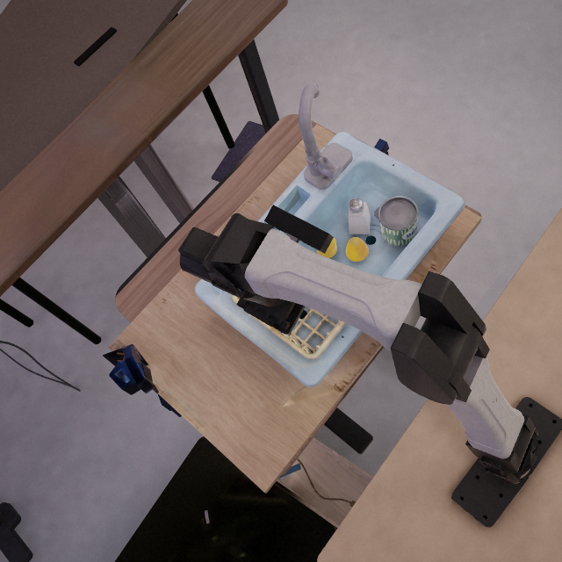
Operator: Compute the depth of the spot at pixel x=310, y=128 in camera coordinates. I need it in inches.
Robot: About 37.8 in.
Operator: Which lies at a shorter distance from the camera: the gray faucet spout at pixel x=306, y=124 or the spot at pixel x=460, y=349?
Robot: The spot at pixel x=460, y=349.
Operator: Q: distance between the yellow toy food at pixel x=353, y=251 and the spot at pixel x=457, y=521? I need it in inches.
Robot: About 17.5 in.
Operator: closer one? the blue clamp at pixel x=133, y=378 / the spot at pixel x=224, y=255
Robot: The spot at pixel x=224, y=255.
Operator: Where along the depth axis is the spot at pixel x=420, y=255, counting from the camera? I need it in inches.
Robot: About 38.2 in.
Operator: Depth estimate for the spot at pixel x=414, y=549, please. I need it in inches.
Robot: About 36.0 in.
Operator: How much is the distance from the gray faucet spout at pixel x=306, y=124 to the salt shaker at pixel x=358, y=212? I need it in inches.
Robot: About 6.7 in.
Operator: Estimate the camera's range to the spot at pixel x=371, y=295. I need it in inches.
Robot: About 24.2 in.
